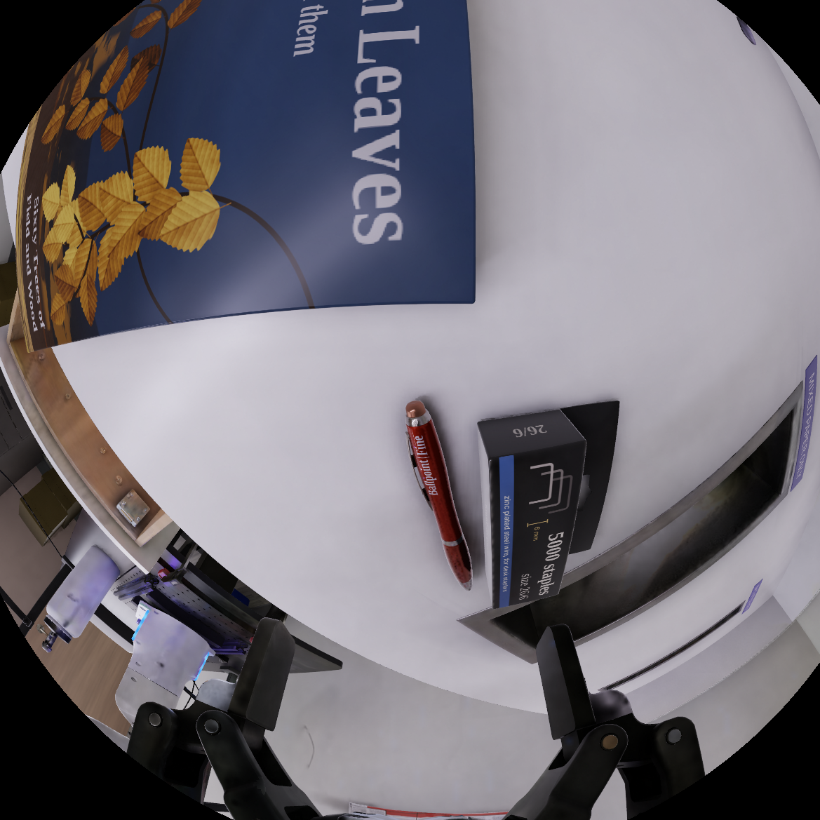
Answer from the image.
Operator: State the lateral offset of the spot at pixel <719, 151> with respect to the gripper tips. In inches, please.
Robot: 6.4in to the right.
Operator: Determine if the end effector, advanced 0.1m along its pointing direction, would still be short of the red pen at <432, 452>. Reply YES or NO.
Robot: NO.
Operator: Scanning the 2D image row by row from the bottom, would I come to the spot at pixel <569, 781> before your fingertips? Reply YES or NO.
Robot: YES.
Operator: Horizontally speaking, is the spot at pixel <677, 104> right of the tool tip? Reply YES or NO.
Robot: YES.
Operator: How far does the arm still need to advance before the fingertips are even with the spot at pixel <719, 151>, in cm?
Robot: 7.3cm.
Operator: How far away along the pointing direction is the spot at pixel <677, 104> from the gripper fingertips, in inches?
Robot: 2.8in.
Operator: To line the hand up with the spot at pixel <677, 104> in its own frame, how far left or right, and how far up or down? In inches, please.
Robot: 5.1in to the right, 8.3in up.
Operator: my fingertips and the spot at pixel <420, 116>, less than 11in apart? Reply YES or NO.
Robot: YES.
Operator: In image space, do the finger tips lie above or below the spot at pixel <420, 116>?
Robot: Below.
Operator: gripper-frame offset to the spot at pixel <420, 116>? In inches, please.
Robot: 0.1in to the right, 5.9in up, 0.9in forward.
